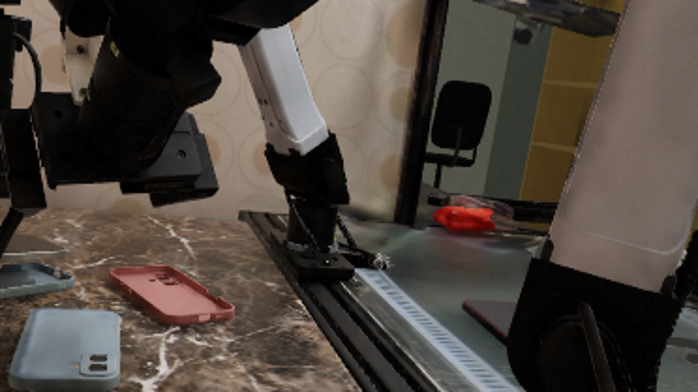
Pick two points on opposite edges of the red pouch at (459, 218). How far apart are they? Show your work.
Physical span ≈ 9.5 cm
Edge pixels: (433, 218), (489, 218)
Apparent span = 489 − 433 = 56 px
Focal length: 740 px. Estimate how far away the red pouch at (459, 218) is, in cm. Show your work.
Distance from the camera = focal length × physical span / apparent span = 740 × 9.5 / 56 = 125.5 cm
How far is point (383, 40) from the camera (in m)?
1.21
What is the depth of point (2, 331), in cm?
60.5
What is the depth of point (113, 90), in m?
0.41
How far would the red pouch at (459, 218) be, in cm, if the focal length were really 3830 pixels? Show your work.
Distance from the camera = focal length × physical span / apparent span = 3830 × 9.5 / 56 = 649.7 cm
